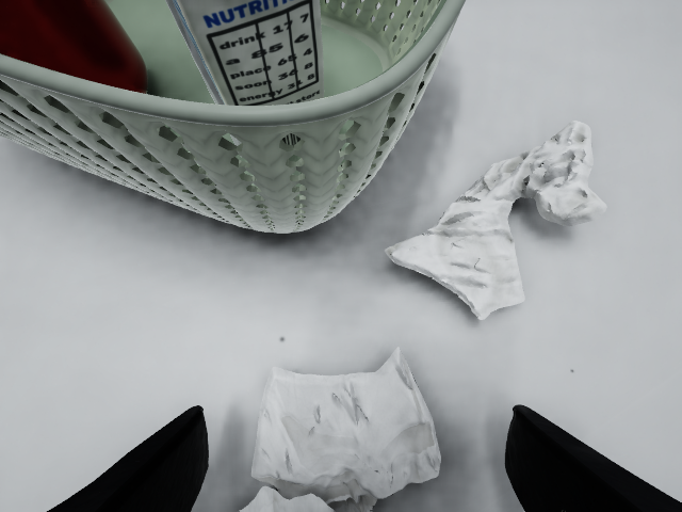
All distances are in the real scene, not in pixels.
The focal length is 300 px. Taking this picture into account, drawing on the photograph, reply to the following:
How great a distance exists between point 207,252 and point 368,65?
0.128 meters

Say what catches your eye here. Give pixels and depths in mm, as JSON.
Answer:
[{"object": "white crumpled tissue", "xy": [391, 441], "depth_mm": 105}]

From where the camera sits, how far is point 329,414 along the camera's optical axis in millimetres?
112

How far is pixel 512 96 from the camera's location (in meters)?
0.165

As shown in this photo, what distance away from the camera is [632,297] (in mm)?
135

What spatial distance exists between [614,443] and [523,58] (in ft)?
0.640

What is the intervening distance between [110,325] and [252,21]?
0.413 feet

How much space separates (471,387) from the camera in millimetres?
123

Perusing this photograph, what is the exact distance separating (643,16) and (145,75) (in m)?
0.287

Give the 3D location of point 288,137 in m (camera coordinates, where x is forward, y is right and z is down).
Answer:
(0.131, -0.023, -0.052)

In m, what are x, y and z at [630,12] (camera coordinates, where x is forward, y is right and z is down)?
(0.185, 0.178, -0.150)

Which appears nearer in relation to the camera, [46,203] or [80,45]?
[80,45]

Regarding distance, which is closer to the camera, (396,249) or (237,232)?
(396,249)

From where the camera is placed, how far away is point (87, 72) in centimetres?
11.4

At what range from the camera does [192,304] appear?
0.423 ft

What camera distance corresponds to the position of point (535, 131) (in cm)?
15.9

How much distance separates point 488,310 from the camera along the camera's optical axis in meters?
0.120
